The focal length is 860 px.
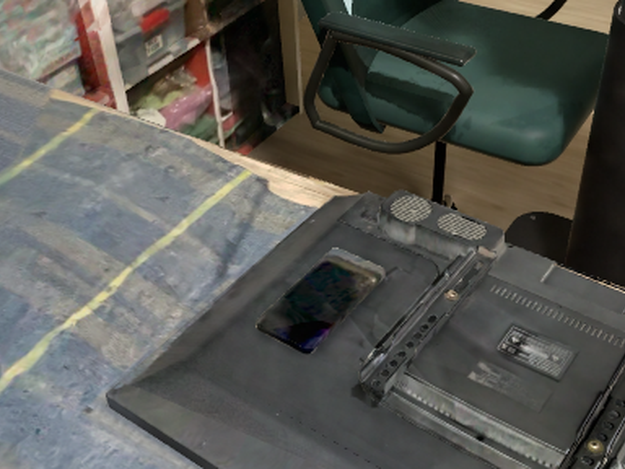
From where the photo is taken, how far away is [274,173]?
1269 millimetres

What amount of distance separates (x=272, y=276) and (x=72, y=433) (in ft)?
0.942

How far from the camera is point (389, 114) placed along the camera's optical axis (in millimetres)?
1709

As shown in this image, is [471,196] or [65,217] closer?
[65,217]

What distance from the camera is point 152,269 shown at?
3.649ft

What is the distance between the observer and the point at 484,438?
0.812 meters

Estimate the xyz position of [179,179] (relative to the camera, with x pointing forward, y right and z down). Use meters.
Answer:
(1.263, -0.195, -0.080)

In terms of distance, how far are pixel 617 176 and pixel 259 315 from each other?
70.1 centimetres

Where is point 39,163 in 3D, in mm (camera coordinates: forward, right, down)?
(1310, -415, -108)

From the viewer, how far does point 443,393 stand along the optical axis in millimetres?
833

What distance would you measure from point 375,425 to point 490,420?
113mm

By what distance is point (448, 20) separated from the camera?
1920 mm

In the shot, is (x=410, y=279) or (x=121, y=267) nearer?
(x=410, y=279)

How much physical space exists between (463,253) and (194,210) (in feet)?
1.303

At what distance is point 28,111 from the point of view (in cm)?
143.0

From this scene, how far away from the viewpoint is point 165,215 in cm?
119.8

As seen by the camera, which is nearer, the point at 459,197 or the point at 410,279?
the point at 410,279

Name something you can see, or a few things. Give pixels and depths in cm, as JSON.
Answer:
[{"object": "smartphone", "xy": [305, 308], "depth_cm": 96.2}]
